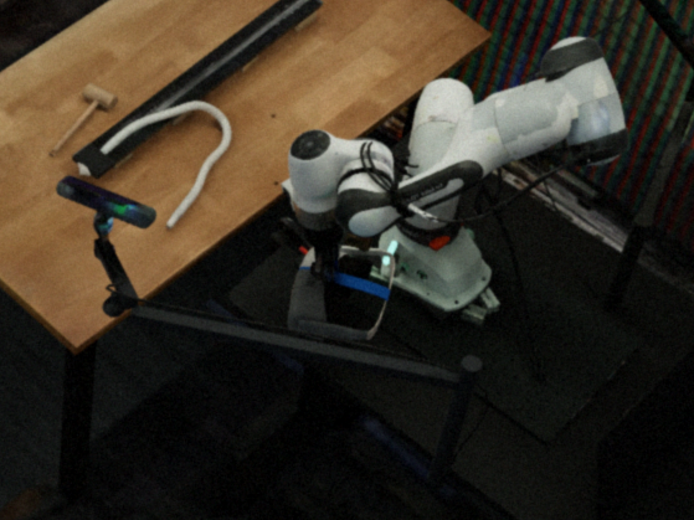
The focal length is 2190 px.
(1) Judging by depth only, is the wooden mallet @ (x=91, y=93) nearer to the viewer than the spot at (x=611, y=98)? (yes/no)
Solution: No.
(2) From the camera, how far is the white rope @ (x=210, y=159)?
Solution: 4.35 m.
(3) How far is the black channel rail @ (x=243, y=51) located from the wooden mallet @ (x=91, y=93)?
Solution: 0.33 m.
